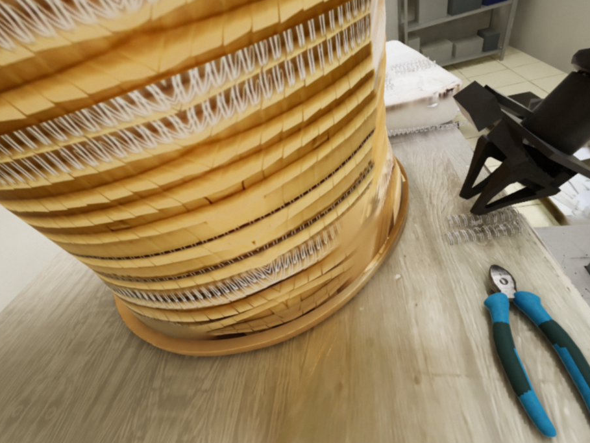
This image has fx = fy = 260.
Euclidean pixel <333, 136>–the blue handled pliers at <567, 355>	25.5 centimeters.
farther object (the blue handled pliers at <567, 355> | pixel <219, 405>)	Pixel <219, 405>.
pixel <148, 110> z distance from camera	14.2 centimeters.
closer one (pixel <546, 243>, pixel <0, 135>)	Pixel <0, 135>.
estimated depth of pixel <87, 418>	30.1 centimeters.
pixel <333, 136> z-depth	20.5 centimeters.
